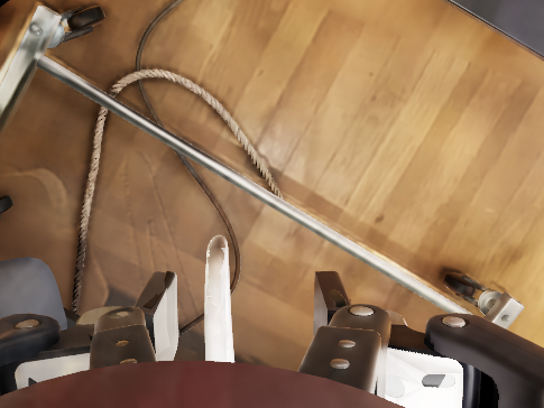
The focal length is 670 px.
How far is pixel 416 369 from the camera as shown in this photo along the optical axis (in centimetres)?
13.7

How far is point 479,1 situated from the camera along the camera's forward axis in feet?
2.64

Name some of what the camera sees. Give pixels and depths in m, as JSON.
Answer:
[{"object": "metal clothes rack", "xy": [48, 35], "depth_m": 0.786}, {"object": "cord", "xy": [240, 136], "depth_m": 0.932}]

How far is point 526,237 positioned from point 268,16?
0.50 metres

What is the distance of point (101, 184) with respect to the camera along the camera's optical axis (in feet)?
3.11

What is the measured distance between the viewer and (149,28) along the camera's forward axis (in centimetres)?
89.1

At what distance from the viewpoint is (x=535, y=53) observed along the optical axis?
0.83 meters

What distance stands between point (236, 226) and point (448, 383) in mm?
845

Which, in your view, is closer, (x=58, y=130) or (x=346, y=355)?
(x=346, y=355)

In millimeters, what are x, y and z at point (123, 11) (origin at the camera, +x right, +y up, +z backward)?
(-197, 256, -890)

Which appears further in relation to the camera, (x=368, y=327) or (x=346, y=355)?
(x=368, y=327)

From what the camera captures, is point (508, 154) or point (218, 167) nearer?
point (218, 167)

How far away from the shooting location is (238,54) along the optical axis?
3.000 ft

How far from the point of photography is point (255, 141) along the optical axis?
946mm

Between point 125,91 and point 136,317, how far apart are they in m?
0.81

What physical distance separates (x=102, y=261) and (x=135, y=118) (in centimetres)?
25.6

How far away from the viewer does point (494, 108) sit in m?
0.96

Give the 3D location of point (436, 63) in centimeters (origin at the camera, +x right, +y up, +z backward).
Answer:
(22.9, 19.6, -93.6)
